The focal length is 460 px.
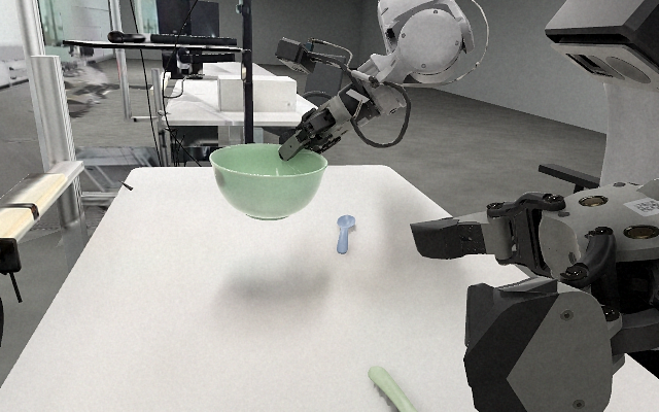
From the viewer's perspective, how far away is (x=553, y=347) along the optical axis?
16.3cm

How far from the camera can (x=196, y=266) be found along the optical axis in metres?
0.73

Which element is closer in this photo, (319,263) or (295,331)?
(295,331)

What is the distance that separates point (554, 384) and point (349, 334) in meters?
0.44

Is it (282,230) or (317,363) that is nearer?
(317,363)

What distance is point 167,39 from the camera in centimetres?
148.4

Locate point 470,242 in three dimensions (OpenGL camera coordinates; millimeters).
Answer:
(82, -21, -270)

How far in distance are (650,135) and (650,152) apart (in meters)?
0.02

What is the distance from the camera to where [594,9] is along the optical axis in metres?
0.17

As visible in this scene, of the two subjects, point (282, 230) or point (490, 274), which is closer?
point (490, 274)

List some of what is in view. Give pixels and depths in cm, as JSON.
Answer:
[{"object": "blue spoon", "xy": [343, 224], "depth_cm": 92.6}, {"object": "green bowl", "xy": [250, 172], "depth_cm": 66.3}, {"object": "light green spoon", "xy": [394, 393], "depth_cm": 47.2}]

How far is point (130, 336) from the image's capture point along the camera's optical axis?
1.836 feet

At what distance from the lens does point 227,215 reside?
0.94 m

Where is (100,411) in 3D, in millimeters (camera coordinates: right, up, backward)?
(-223, -200, -449)

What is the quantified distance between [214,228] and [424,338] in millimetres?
461

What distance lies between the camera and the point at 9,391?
0.47 metres

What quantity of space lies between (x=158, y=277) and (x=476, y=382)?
61.2cm

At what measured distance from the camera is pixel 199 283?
683 millimetres
